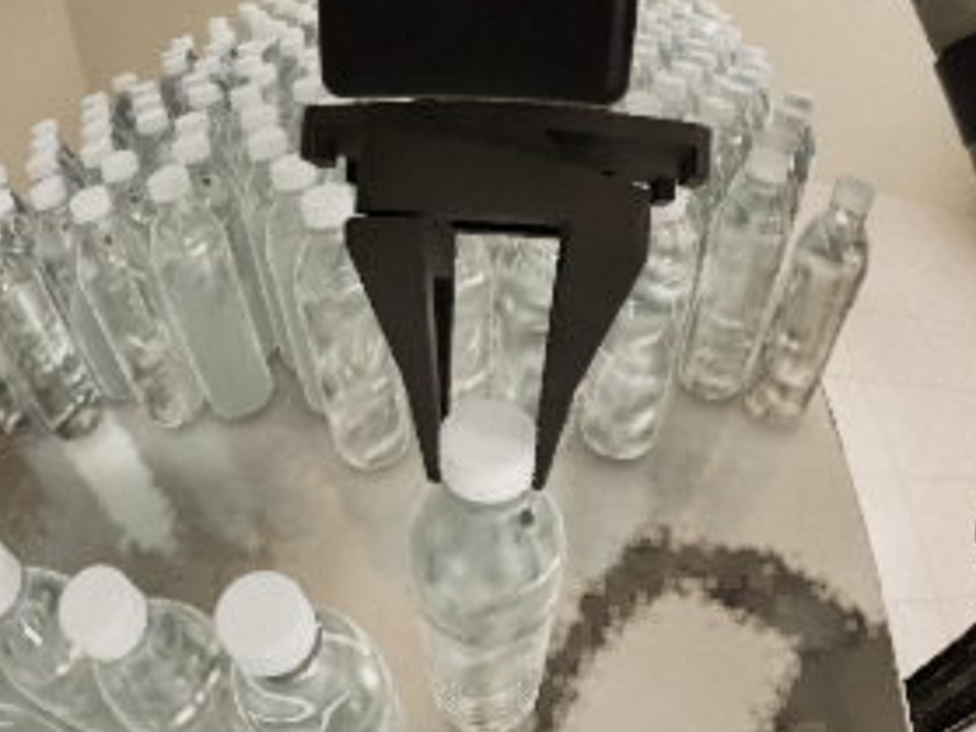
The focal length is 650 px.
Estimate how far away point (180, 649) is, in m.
0.194
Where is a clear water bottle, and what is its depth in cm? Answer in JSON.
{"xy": [344, 709], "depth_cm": 19.4}
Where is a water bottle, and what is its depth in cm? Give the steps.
Position in the image: (491, 653)
Edges: (413, 602), (552, 613)
Apparent span = sqrt((552 - 413)**2 + (613 - 602)**2) = 139 px
Physical span ~ 4.9 cm
Depth = focal length * physical span / apparent span = 650 * 4.9 / 139 = 22.9 cm
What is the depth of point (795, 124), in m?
0.441
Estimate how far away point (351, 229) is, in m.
0.143
